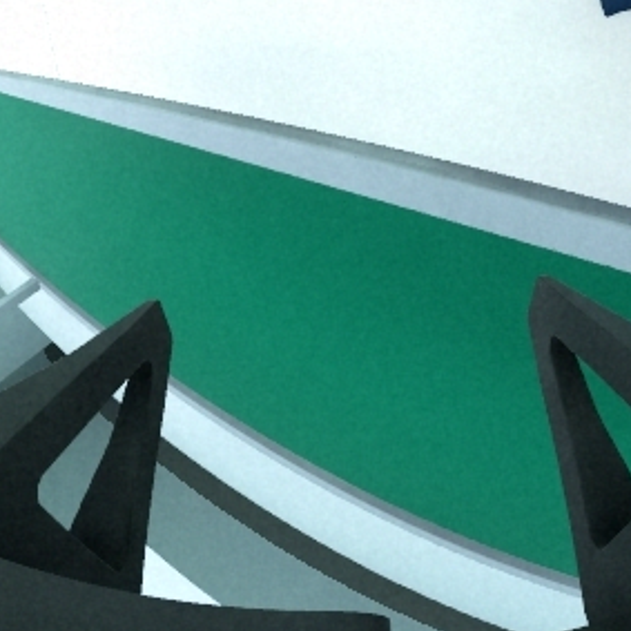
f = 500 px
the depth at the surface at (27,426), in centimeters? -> 6.7 centimeters
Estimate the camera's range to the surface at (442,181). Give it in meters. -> 0.275 meters
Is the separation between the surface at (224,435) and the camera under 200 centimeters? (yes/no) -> yes
